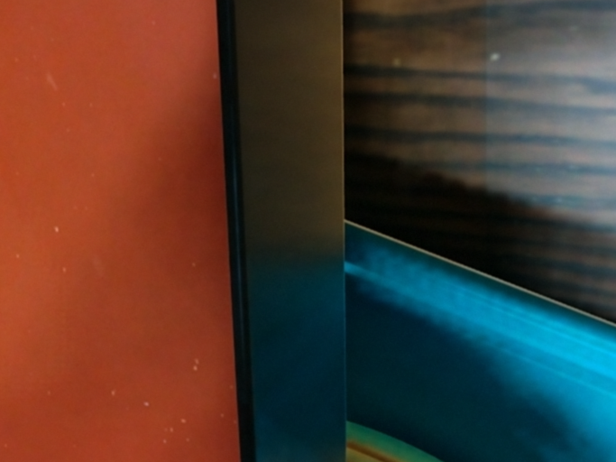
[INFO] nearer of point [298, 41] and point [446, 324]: Point [298, 41].
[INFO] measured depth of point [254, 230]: 7.2 centimeters.
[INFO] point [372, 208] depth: 16.9 centimeters.
